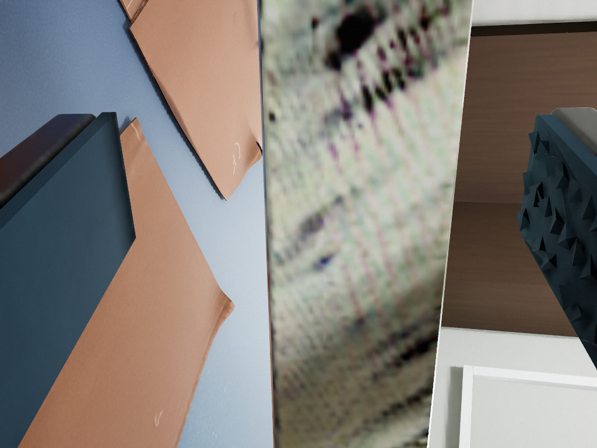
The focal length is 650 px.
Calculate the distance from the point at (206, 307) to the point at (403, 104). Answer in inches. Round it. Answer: The point at (206, 307) and the point at (403, 104) sit about 17 in from each other.
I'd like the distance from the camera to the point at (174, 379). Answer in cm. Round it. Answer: The range from the camera to the point at (174, 379) is 45 cm.
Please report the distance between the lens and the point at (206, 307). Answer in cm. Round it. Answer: Looking through the camera, the point at (206, 307) is about 49 cm away.
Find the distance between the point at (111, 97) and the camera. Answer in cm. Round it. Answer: In camera coordinates, the point at (111, 97) has a depth of 36 cm.
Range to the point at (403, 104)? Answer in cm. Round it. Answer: The camera sees the point at (403, 104) at a depth of 7 cm.
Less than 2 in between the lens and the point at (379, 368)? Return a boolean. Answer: False
